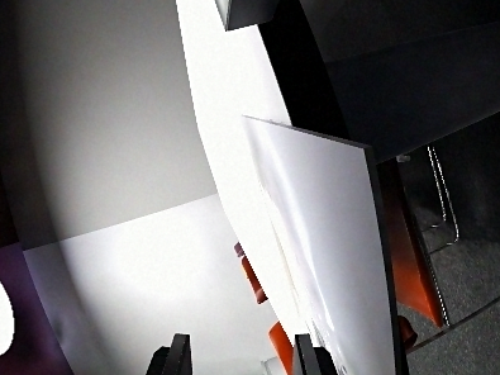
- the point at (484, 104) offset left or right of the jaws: right 22.4 cm
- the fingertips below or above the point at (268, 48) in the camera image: below
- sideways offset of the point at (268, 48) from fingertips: right 1.3 cm
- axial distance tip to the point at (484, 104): 15.6 cm
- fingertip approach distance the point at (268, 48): 5.1 cm
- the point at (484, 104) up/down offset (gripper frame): up 11.0 cm
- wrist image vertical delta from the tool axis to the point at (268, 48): up 12.9 cm
